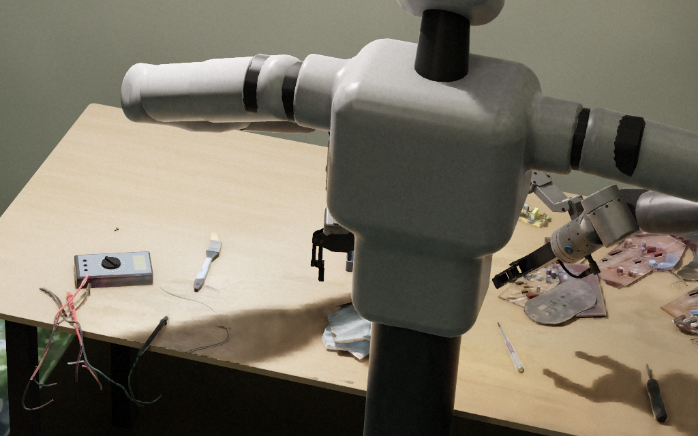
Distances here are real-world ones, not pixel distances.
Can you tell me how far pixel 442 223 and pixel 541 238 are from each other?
2.724 feet

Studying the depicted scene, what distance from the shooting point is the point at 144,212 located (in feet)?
11.416

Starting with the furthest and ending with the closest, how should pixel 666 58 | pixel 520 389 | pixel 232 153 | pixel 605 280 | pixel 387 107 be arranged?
pixel 666 58 → pixel 232 153 → pixel 605 280 → pixel 520 389 → pixel 387 107

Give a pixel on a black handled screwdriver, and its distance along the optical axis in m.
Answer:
(658, 416), 3.062 m

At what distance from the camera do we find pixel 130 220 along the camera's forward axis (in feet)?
11.338

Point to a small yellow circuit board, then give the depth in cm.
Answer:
(532, 219), 351.3 cm

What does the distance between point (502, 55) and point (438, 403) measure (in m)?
1.317

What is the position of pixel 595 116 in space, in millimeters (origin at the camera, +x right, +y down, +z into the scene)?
(321, -133, 2636)

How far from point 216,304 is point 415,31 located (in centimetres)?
103.8

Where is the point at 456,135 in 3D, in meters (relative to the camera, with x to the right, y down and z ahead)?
(0.138, -0.106, 2.601)

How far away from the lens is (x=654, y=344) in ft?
10.624

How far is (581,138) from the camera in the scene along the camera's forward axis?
2.632m

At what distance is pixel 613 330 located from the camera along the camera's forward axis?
3.265 metres

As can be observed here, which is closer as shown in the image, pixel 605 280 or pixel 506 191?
pixel 506 191

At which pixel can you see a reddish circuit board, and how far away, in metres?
[645,253], 3.447 metres

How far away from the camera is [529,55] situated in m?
4.054

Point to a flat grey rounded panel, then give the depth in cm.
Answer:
[568,293], 332.8 cm

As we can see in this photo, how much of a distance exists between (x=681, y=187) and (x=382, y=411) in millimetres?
575

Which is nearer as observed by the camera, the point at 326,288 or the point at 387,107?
the point at 387,107

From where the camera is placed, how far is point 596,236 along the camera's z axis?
2926 mm

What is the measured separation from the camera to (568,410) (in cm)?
308.3
